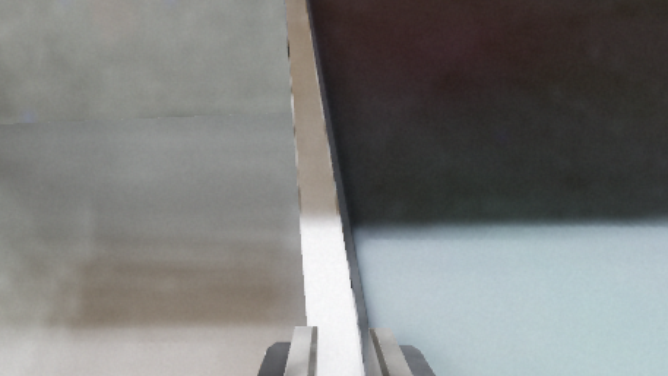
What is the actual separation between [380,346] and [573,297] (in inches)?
3.02

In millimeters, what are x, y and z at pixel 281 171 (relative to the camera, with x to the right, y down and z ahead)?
(-75, -24, 647)

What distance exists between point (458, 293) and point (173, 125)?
26.15 inches

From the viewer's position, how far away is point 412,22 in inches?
11.59

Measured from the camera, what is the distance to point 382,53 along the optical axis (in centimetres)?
26.7

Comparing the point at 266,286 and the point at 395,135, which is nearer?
the point at 395,135

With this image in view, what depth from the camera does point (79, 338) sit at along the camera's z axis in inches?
18.82

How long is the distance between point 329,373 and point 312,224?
0.051m

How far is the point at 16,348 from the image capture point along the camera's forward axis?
18.56 inches

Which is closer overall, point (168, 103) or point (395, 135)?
point (395, 135)

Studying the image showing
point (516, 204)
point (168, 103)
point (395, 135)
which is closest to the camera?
point (516, 204)

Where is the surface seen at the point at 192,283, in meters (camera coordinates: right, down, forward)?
(-0.162, 0.107, 0.522)

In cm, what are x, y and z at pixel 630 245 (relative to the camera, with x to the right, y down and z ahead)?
(10.7, 2.0, 16.8)

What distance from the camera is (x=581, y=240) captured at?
170 millimetres

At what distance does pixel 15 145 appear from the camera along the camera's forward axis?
2.302 feet

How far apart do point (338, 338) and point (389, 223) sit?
0.059m

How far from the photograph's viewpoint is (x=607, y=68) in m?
0.251

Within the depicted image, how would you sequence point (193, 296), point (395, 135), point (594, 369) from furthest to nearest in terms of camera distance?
point (193, 296) → point (395, 135) → point (594, 369)

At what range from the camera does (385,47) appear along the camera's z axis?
272mm

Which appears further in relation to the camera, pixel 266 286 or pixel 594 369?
pixel 266 286

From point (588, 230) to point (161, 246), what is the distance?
1.627ft

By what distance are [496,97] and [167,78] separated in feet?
2.026

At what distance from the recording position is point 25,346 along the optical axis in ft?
1.553
